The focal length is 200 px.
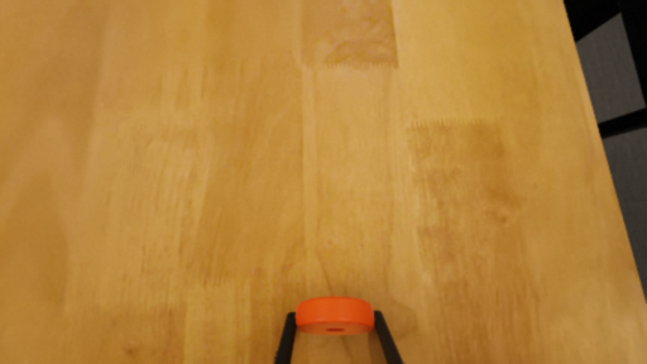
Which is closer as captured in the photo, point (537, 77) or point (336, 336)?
point (336, 336)

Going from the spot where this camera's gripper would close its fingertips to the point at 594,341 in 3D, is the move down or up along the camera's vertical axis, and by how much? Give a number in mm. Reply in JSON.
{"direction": "down", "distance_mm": 28}

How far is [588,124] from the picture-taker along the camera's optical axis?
154mm

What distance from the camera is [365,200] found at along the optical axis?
0.465 ft

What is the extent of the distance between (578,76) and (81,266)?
1.265 feet

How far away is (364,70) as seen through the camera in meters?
0.158

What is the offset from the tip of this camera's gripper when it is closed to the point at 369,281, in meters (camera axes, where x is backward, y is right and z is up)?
(-0.031, 0.025, 0.009)

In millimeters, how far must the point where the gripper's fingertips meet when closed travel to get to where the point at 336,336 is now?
35

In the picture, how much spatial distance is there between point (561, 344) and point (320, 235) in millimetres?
168

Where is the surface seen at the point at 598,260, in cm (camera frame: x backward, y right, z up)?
(-13.7, 18.6, -5.4)

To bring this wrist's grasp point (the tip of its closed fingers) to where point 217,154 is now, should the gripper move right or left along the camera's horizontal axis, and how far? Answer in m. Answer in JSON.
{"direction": "left", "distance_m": 0.081}

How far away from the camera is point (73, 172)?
142mm

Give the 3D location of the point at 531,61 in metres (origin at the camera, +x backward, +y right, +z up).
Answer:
(-0.162, 0.166, 0.096)

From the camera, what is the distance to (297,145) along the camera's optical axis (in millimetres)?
147

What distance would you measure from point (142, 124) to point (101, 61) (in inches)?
2.52

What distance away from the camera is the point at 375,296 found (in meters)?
0.132

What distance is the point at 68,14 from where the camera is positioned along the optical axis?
16.2 cm

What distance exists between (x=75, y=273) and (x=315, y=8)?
0.843 ft

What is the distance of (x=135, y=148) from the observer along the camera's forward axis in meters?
0.145

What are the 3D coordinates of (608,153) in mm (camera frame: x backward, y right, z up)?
(-869, 1223, 122)

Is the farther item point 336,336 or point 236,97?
point 236,97

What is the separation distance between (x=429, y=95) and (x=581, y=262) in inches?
6.07

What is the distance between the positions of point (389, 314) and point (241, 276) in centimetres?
9.9

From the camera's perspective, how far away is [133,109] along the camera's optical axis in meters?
0.150
